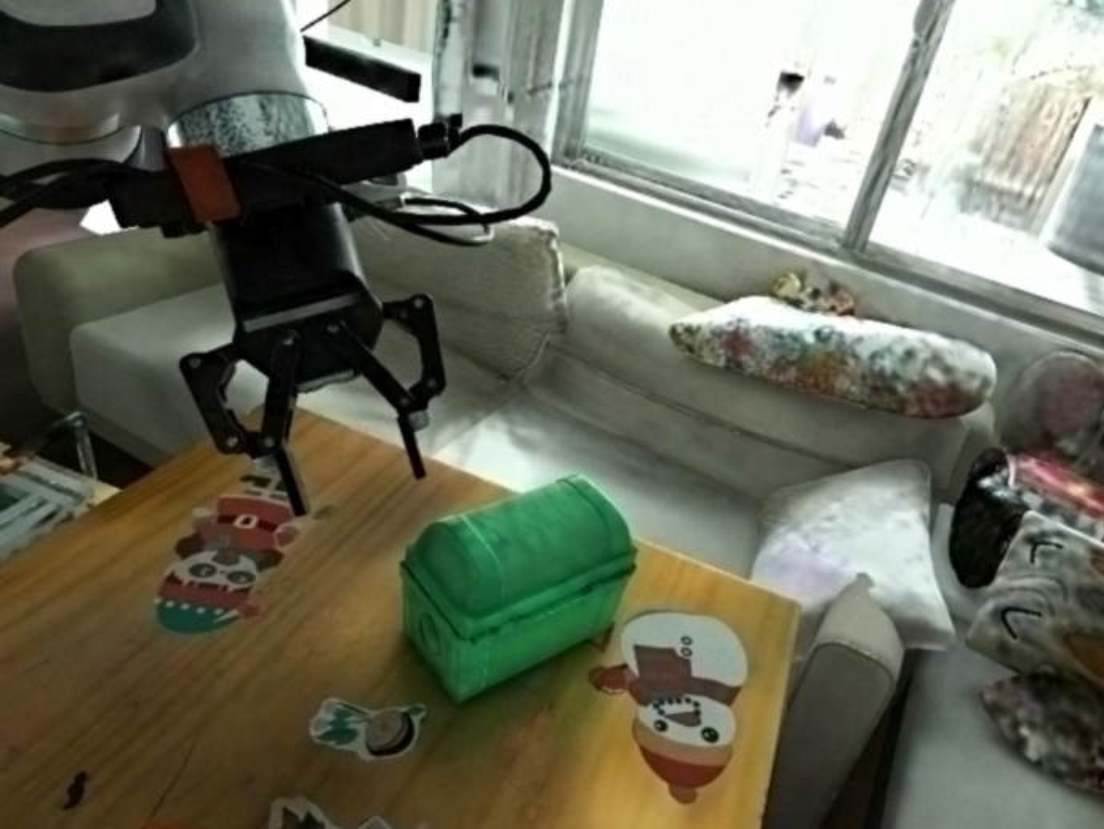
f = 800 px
Q: Okay, the patterned pillow near (784, 359) versus the green treasure chest: which one's closer to the camera? Format: JSON
A: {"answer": "green treasure chest"}
Q: Looking at this picture, how long is the patterned pillow near (784, 359), in meters? Format: JSON
A: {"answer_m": 0.68}
Q: Planning a pinch grasp on the green treasure chest: how wide is it, in meters? Format: JSON
A: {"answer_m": 0.16}
Q: Could you estimate how far the white pillow near (818, 552) is from the camera, in meters? Format: JSON
A: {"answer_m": 1.46}
Q: how far away is the mauve-grey cushion near (1040, 410) from the camera in this shot
[meters] Format: JSON
A: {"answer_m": 1.82}
